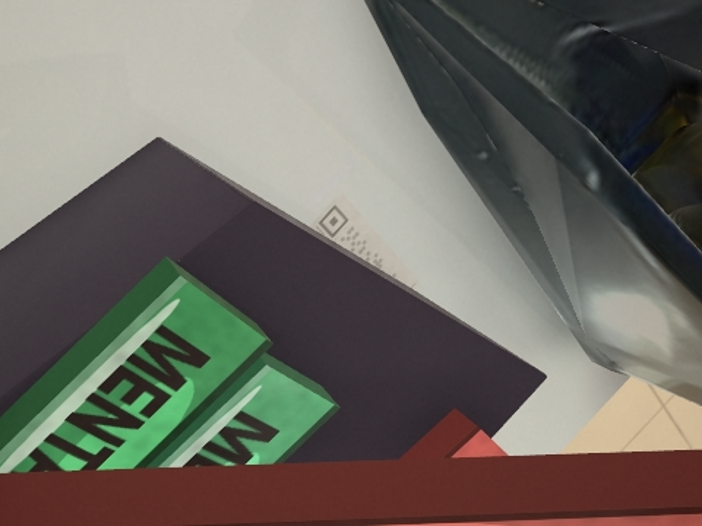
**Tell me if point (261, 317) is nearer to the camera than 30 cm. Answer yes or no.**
Yes.

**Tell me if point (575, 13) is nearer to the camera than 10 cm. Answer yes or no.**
No.

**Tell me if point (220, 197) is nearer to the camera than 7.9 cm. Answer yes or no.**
No.

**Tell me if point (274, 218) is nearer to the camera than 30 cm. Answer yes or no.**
Yes.

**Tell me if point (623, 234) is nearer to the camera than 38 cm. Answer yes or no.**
Yes.

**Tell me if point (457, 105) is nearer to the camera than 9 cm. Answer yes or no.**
No.

